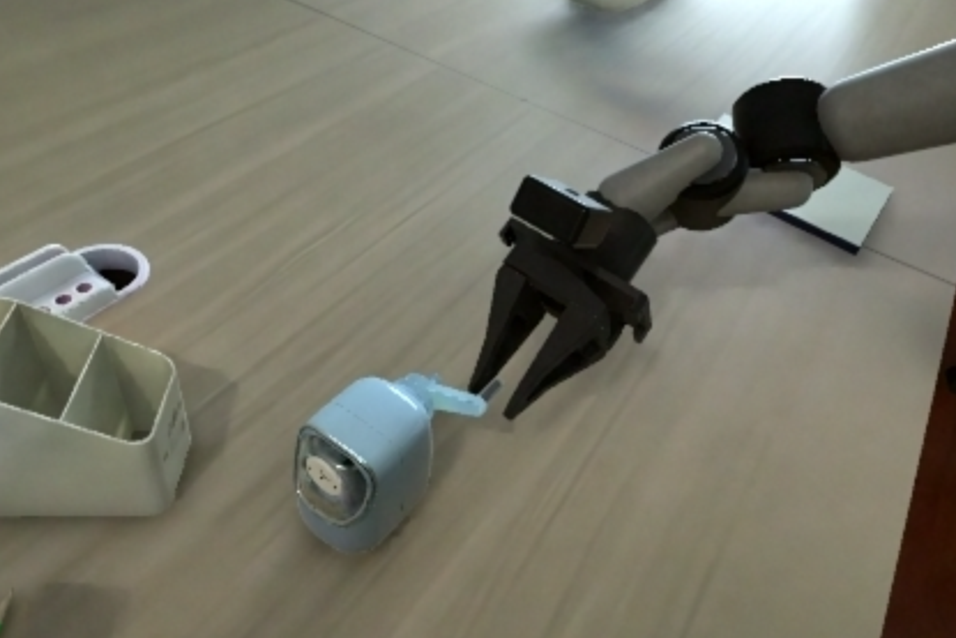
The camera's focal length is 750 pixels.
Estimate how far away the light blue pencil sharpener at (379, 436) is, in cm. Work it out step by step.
Physical span ≈ 10.7 cm
Opposite edges: (310, 529), (425, 377)
Span in pixels = √((425 − 310)² + (529 − 377)²) = 191 px
Distance = focal length × physical span / span in pixels = 750 × 10.7 / 191 = 42.0 cm
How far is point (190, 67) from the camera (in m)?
0.841
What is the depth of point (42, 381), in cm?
44.1
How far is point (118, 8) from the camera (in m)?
0.922
